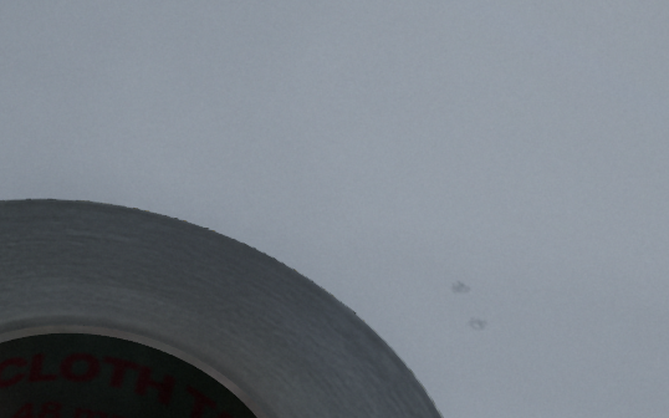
Tell me the distance from the viewpoint to the point at <92, 285>. In cm, please.
Answer:
Maybe 57.6cm.
What is the distance between the camera and the point at <255, 245>, in cm?
Answer:
Estimated at 66.2cm.
Estimate depth: the point at <604, 57>. In cm, please.
Answer:
Estimated at 72.7cm.
Distance of the point at <567, 16> from the lens, in cm?
Answer:
Maybe 73.4cm.
Please tell me the depth of the point at <647, 353> as seen from the camera. In cm, please.
Answer:
Around 66.5cm.
Give an estimate of the distance between the point at <604, 57> and the point at <447, 30>. In cm, please.
Answer:
The distance is about 3.9cm.
Not the pixel distance, the real one: how far is the point at <146, 144> from the point at <567, 16>, in cm?
Answer:
It comes to 11.8cm.
